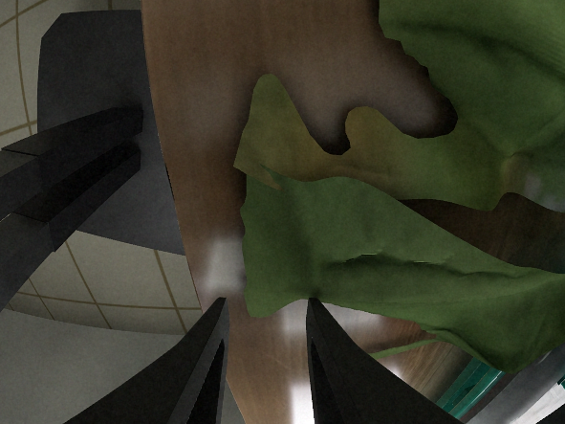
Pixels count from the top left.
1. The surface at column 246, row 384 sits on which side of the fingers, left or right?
left
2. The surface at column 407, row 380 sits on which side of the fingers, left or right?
right
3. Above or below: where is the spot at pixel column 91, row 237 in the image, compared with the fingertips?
above
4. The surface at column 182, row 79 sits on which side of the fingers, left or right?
left
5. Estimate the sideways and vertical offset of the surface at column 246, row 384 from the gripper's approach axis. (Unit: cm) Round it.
2 cm left, then 10 cm down
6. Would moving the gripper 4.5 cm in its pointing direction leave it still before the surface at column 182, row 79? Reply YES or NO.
NO
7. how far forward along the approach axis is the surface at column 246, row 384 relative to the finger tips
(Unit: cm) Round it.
approx. 2 cm
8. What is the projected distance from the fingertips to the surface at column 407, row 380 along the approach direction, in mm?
approx. 23 mm
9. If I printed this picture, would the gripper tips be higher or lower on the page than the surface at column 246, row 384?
higher
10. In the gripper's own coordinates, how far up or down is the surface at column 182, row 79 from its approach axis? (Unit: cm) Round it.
8 cm up
